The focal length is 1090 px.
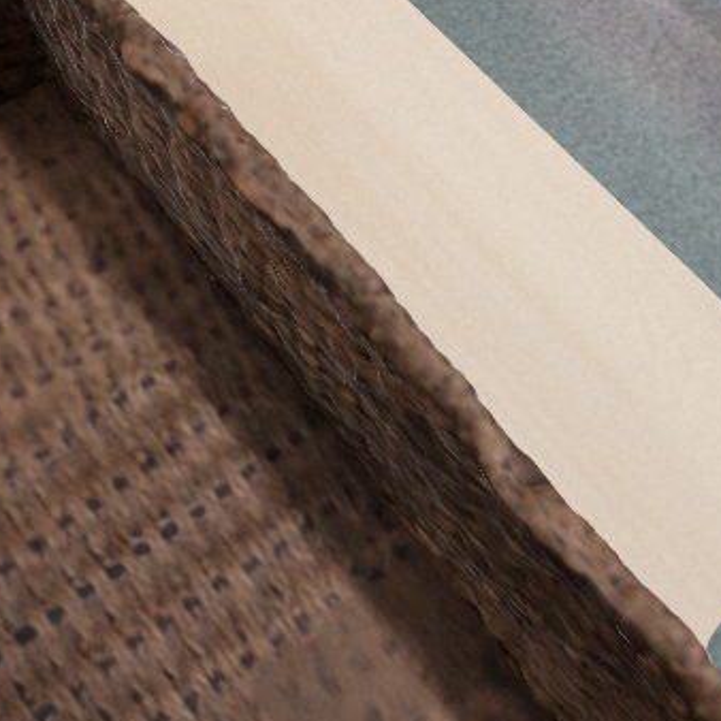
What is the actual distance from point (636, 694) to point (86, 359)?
0.23 meters

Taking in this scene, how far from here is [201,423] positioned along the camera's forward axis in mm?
378

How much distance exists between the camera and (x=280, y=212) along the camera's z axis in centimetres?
27.9

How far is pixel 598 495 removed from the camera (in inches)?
14.77

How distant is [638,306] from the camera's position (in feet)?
1.35

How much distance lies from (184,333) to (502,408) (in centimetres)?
11.8

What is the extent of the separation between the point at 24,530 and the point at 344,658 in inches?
4.57

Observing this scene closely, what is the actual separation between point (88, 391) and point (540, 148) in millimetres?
203

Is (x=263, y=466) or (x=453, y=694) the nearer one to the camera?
(x=453, y=694)

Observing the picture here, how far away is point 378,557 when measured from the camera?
1.165 ft

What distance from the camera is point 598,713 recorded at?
0.945 feet

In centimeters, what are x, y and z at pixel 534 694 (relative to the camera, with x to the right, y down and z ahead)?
(5.4, 10.4, 33.4)

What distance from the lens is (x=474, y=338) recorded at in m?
0.40

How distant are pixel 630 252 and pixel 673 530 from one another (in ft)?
0.37

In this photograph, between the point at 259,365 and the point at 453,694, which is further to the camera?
the point at 259,365

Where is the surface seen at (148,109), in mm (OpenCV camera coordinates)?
(-65, -77, 339)

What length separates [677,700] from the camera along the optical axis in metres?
0.23

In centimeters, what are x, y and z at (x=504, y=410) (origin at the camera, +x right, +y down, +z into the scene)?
(5.1, 1.8, 39.0)

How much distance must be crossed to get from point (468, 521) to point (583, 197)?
0.18m

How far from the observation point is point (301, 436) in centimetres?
37.7
